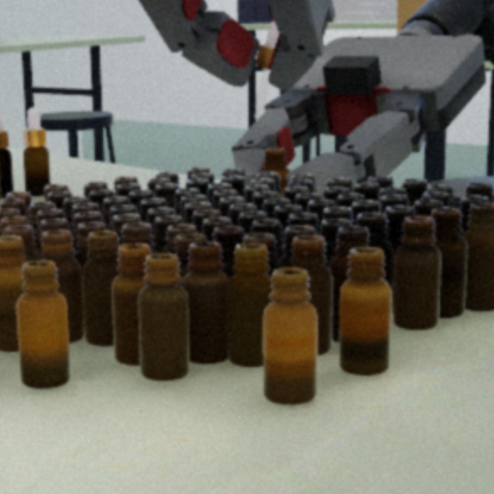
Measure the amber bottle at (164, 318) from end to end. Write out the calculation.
True span ≈ 6.0 cm
Edges: (164, 254), (164, 380)
Span in the image = 380 - 254 = 126 px
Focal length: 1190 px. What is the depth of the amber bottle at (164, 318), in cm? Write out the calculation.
Distance = focal length × true span / span in the image = 1190 × 6.0 / 126 = 56.7 cm
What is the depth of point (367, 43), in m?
1.064
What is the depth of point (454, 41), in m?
1.018
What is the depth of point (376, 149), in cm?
90.2
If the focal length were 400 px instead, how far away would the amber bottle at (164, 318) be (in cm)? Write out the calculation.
Distance = focal length × true span / span in the image = 400 × 6.0 / 126 = 19.0 cm
